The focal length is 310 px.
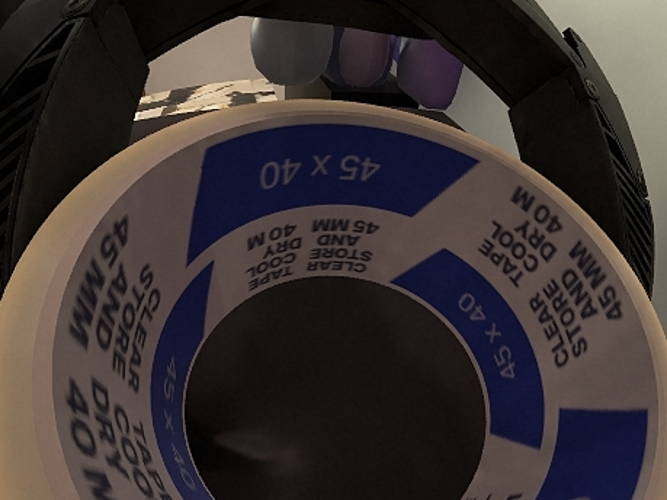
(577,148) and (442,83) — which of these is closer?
(577,148)

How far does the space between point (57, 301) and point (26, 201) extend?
0.048ft

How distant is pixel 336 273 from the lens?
3.45 inches

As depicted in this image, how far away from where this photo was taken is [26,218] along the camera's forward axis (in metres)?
0.022

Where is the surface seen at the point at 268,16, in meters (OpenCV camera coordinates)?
(-0.019, -0.071, 0.073)

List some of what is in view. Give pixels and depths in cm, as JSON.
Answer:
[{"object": "packing tape roll", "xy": [106, 311], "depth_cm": 2.8}]

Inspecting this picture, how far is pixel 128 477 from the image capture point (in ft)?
0.060

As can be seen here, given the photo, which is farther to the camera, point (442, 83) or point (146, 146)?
point (442, 83)

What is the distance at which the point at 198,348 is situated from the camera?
6.4cm

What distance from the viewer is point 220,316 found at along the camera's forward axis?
0.230 ft

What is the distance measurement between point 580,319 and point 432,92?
40.6cm

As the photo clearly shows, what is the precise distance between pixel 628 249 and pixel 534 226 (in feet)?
0.071

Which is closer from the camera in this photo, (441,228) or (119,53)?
(119,53)

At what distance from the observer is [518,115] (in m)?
0.067

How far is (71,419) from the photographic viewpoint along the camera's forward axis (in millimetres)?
15

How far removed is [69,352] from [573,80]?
96 mm

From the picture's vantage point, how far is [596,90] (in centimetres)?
4.5

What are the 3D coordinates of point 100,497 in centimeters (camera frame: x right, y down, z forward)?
(-1.6, 1.8, 1.2)
